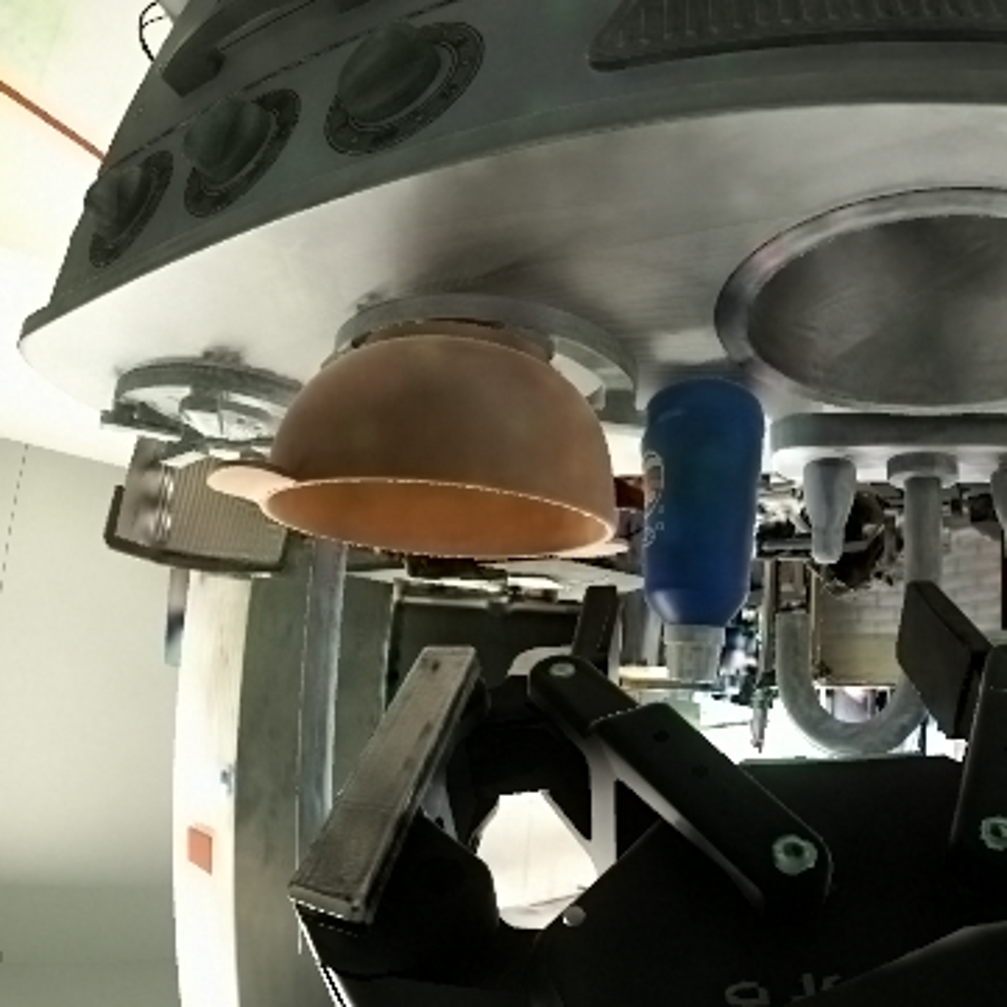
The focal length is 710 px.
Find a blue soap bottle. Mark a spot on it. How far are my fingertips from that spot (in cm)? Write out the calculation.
Where the fingertips would meet: at (759, 603), depth ~ 17.1 cm
Blue soap bottle: at (715, 495), depth ~ 27.1 cm
Forward = object depth - fingertip depth = 27.1 - 17.1 = 10.0 cm
Right of the fingertips ~ 0.4 cm
Down from the fingertips ~ -3.6 cm
Distance = sqrt(forward**2 + right**2 + down**2) = sqrt(10.0**2 + 0.4**2 + (-3.6)**2) = 10.6 cm
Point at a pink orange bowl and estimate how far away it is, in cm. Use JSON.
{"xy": [464, 453], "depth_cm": 17.7}
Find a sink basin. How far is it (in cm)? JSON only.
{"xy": [972, 288], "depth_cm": 26.1}
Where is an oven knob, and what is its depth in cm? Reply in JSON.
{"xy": [104, 193], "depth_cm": 21.0}
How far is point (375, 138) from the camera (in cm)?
17.8
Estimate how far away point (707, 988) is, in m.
0.062
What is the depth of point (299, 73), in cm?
20.3
